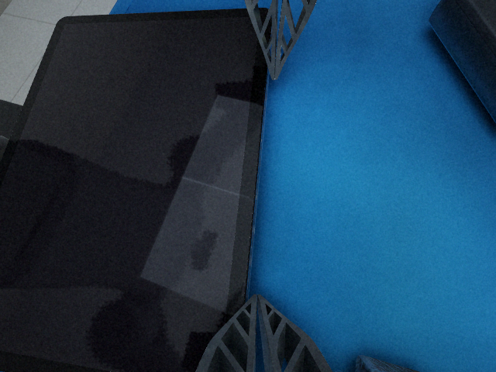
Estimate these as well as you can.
depth of the point at (x=273, y=66)
14.3 cm
What's the horizontal offset of the point at (x=442, y=56) from the tool tip in this view?
11.6 cm right
What tool-frame translation puts the tip on the point at (x=115, y=30)?
10.1 cm left / 15.1 cm up / 9.3 cm forward
How much should the hand move up or down, in its own frame, to line up with the point at (x=273, y=66)?
11.8 cm up
Operator check: the point at (x=273, y=66) left or right of TCP?
right
What is the distance between the camera and the point at (x=442, y=56)?
15.2 cm
